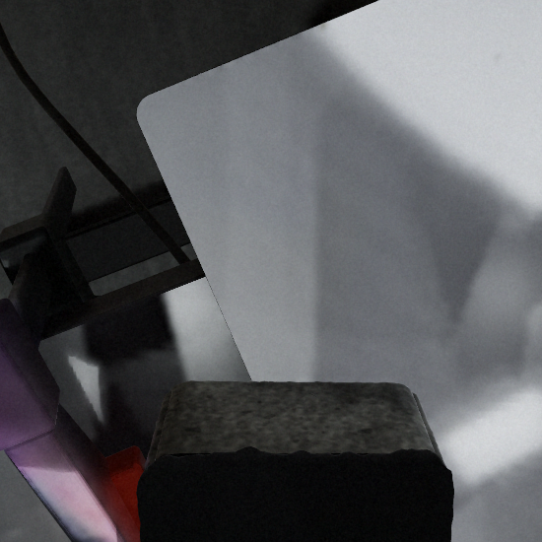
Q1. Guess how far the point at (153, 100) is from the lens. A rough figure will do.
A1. I'd say 0.20 m.

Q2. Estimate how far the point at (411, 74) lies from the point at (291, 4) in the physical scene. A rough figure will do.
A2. That's roughly 0.91 m.

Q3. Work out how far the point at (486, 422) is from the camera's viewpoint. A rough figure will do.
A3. The camera is 0.23 m from the point at (486, 422).

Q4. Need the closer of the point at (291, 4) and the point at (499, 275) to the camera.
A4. The point at (499, 275) is the nearer one.

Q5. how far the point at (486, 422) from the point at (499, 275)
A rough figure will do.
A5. Straight line: 0.05 m.

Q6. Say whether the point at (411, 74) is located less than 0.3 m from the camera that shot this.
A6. Yep.

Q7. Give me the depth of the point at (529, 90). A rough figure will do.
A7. About 0.20 m.

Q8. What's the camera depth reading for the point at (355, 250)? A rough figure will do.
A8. Close to 0.21 m.

